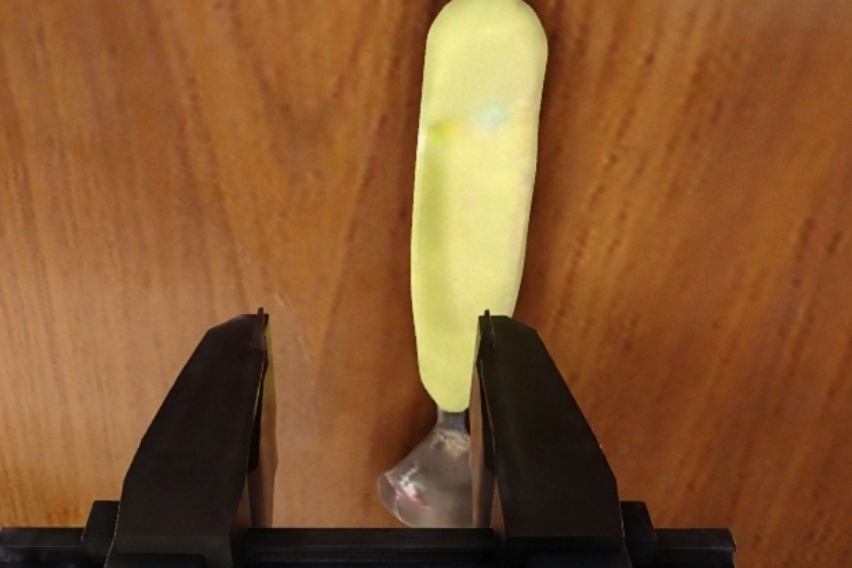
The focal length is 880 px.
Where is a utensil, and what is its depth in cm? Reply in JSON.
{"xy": [492, 153], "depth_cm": 14.9}
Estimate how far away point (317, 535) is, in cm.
11.9
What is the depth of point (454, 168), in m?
0.15
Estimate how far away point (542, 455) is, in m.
0.12
